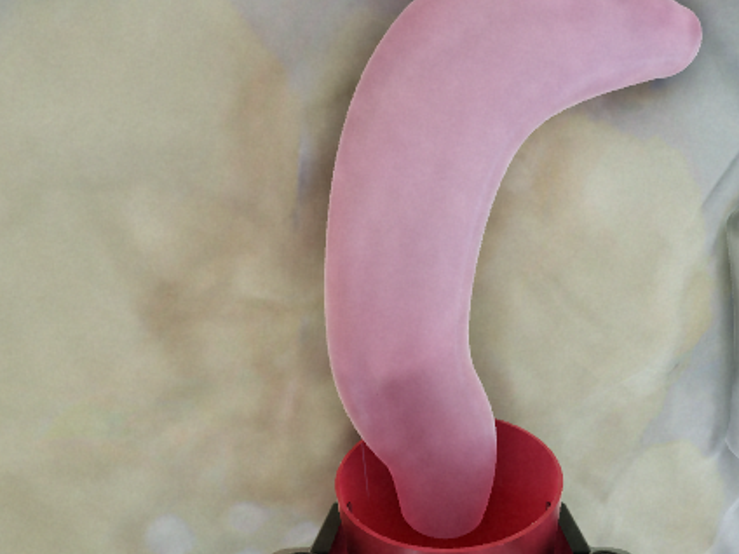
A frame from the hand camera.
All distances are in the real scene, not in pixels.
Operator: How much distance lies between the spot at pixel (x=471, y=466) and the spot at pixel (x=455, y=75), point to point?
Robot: 123 millimetres
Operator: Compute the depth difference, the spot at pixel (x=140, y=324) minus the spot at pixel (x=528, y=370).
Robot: -36 millimetres
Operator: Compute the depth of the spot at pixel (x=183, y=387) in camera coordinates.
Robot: 190 millimetres
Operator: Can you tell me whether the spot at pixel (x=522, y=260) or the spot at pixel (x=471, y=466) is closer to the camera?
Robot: the spot at pixel (x=471, y=466)
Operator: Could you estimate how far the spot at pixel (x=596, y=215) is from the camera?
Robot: 195 millimetres
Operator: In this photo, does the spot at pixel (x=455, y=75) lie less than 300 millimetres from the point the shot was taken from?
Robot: yes
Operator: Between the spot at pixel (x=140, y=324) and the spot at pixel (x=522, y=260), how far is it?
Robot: 139 millimetres
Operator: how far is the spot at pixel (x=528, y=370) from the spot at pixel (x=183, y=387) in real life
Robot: 135 millimetres
